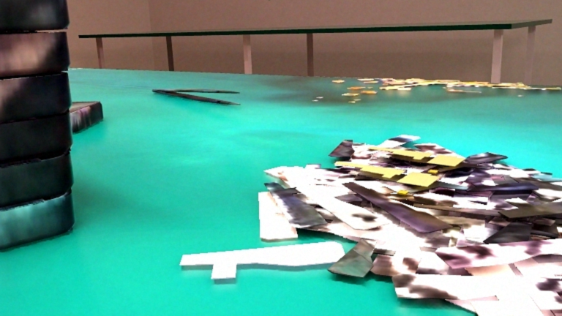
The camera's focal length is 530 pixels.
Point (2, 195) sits 15.3cm from the camera.
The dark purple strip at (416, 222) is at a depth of 15.3cm.
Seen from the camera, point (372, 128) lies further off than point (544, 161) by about 8.1cm.
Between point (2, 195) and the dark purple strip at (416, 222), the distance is 12.1cm.
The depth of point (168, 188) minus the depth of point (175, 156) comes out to -5.1cm.
